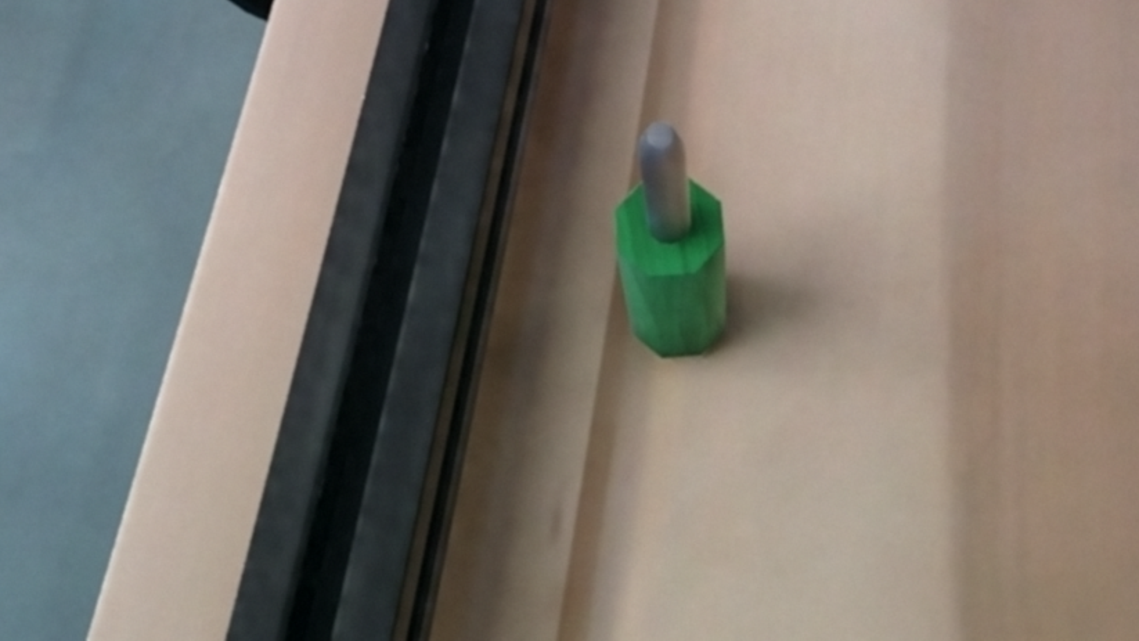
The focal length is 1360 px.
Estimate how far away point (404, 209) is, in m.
0.186
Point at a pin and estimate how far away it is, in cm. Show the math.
Location: (678, 290)
Edge pixels: (615, 243), (725, 236)
Apparent size = √((725 − 615)² + (243 − 236)²) = 110 px
Real size ≈ 1.3 cm
Distance from the camera = focal length × real size ÷ apparent size = 1360 × 1.3 ÷ 110 = 16.1 cm
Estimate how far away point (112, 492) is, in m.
1.010
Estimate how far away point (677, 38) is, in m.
0.210
